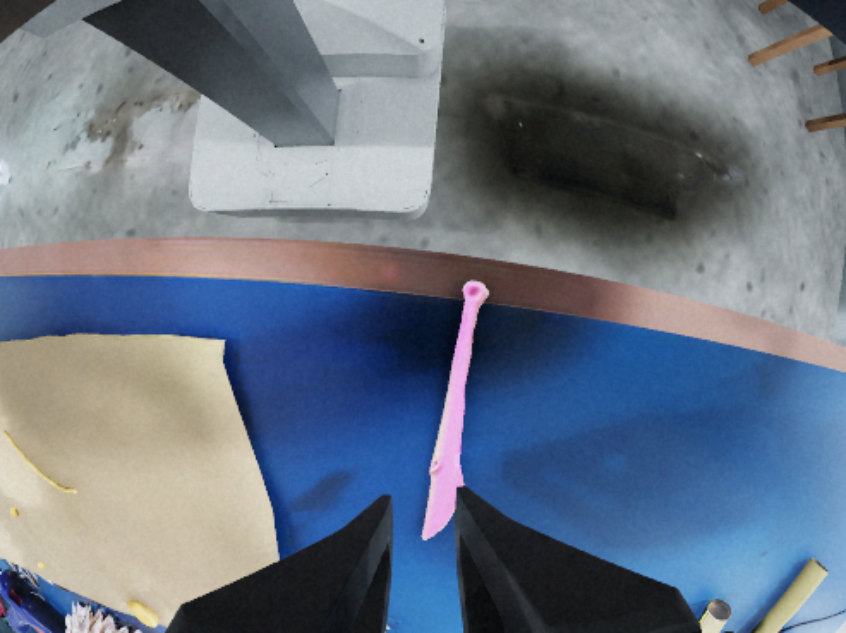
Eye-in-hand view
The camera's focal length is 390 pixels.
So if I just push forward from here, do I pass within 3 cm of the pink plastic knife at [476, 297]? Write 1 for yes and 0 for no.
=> 0
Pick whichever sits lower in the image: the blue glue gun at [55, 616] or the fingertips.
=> the blue glue gun at [55, 616]
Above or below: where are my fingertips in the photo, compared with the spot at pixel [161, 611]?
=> above
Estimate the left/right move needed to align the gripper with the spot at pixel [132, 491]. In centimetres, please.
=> left 14.4 cm
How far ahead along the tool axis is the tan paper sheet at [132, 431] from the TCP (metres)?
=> 0.036 m
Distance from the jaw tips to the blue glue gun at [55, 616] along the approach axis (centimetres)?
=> 2.7 cm
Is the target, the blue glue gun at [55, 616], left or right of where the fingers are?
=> left
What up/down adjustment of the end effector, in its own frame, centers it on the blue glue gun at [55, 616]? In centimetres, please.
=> down 19.8 cm
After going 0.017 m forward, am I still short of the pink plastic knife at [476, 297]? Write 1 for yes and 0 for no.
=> 1
